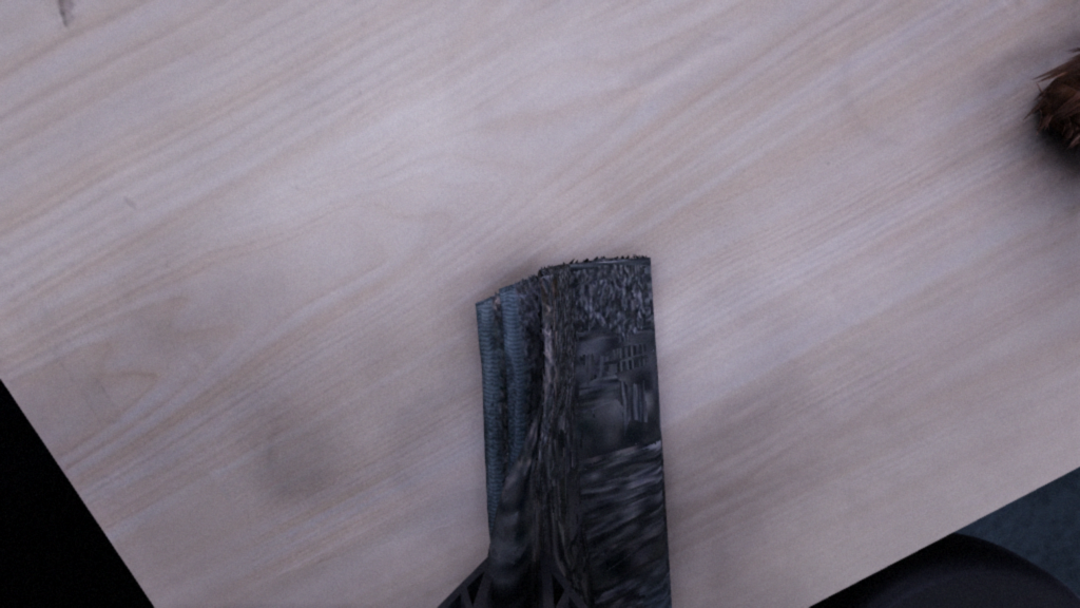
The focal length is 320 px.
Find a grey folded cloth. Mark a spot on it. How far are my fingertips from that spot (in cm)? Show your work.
Where the fingertips would meet: pixel (519, 555), depth ≈ 8.3 cm
Grey folded cloth: pixel (594, 327), depth ≈ 11.9 cm
Forward = object depth - fingertip depth = 11.9 - 8.3 = 3.6 cm
Right of the fingertips ≈ 2.5 cm
Down from the fingertips ≈ -5.6 cm
Straight-line distance = √(forward² + right² + down²) = √(3.6² + 2.5² + (-5.6)²) = 7.1 cm
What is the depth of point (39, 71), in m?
0.13
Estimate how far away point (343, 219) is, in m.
0.14
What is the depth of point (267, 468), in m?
0.14
